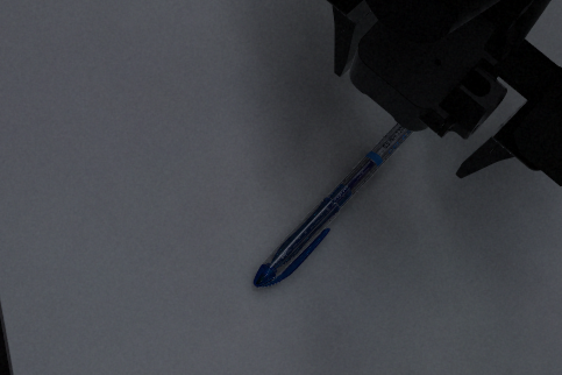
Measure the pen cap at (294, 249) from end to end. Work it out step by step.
True size: about 6.3 cm
Edge pixels: (259, 287), (337, 204)
Apparent size = sqrt((337 - 259)^2 + (287 - 204)^2) = 114 px
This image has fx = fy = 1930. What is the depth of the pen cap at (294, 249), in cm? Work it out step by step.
Distance = focal length * true size / apparent size = 1930 * 6.3 / 114 = 106.7 cm
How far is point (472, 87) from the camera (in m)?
0.912
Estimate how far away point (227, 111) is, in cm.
106.1
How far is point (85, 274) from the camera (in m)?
1.013
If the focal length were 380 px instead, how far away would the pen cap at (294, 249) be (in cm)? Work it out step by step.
Distance = focal length * true size / apparent size = 380 * 6.3 / 114 = 21.0 cm
